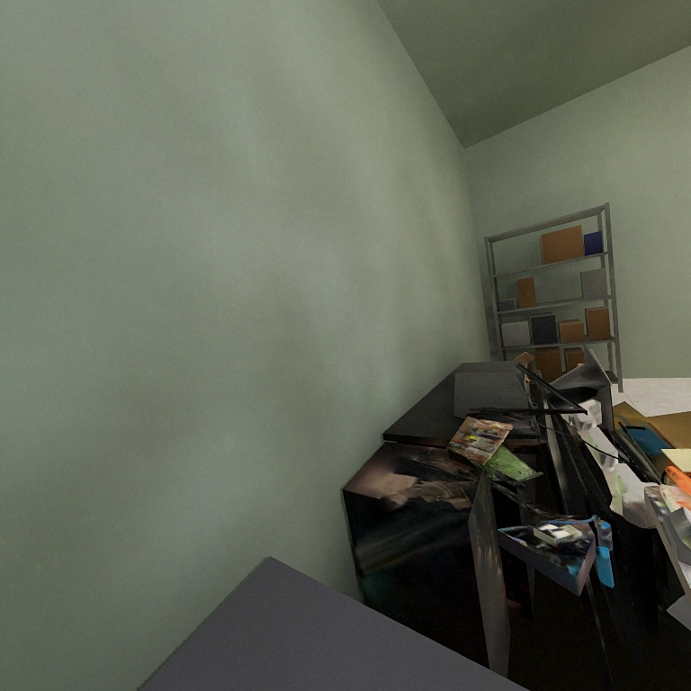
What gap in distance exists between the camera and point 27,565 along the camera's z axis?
38.9 centimetres

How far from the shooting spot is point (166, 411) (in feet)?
1.790

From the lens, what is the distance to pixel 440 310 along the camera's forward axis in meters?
2.078

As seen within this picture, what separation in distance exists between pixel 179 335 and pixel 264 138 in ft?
2.072

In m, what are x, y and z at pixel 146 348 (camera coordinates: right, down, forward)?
(-0.371, 0.006, 0.526)

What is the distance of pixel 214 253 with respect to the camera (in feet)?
2.149

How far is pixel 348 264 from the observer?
111.8 cm

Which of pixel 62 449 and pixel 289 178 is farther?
pixel 289 178

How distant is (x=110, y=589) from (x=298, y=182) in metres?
1.055

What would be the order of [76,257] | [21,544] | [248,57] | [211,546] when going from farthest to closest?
[248,57] > [211,546] > [76,257] > [21,544]

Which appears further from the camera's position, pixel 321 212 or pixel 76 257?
pixel 321 212

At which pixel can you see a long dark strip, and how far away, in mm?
(578, 408), 957 mm

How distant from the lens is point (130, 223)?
0.523 metres

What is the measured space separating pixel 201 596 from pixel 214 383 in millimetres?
425

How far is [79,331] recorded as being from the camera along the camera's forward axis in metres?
0.453

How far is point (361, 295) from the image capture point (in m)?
1.176

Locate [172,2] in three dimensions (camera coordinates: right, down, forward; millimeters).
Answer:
(-382, -758, 624)

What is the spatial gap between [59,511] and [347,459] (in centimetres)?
74.4
